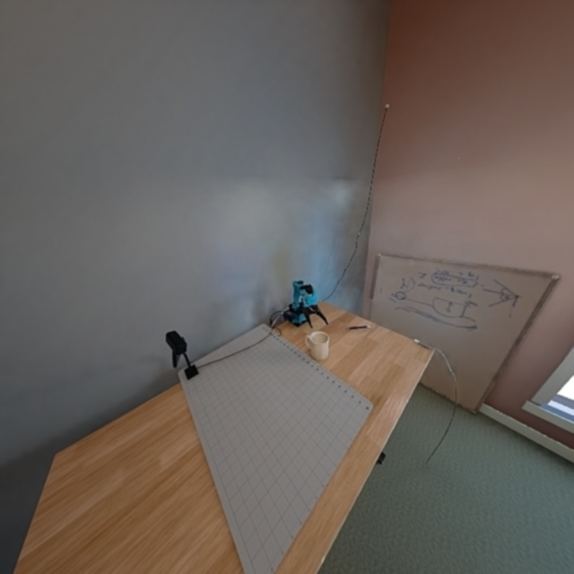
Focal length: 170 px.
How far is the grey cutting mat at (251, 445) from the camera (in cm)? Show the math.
Real size ≈ 45.7 cm
Opposite edges: (190, 409), (323, 489)
Size in the image = √((323 − 190)² + (489 − 409)²) = 155 px
Distance = focal length × real size / size in the image = 170 × 45.7 / 155 = 50.1 cm
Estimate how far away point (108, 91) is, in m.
0.468
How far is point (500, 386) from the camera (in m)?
1.132
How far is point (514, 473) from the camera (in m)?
0.972
